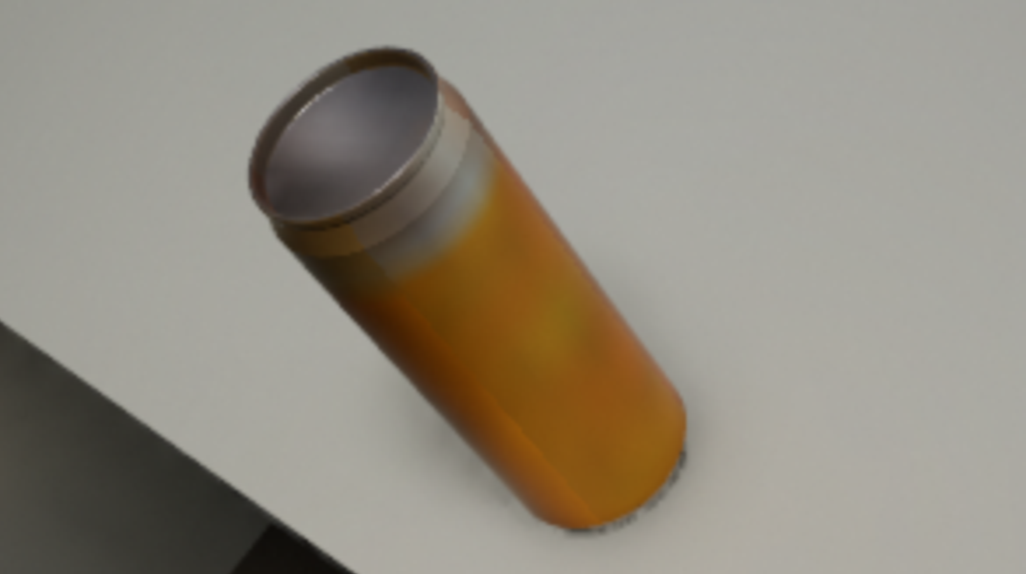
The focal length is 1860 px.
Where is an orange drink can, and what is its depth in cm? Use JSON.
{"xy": [498, 334], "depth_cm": 43.3}
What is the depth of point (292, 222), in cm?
40.5
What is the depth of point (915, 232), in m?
0.504
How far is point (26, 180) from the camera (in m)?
0.729
